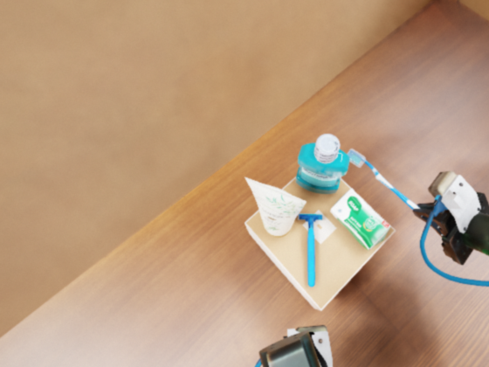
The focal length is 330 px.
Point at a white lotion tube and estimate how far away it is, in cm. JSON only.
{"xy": [282, 204], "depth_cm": 39.6}
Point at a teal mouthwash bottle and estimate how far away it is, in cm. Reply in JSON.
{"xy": [320, 183], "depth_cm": 54.4}
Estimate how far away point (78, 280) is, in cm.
63.4
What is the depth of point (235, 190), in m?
0.702
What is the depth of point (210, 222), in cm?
67.5
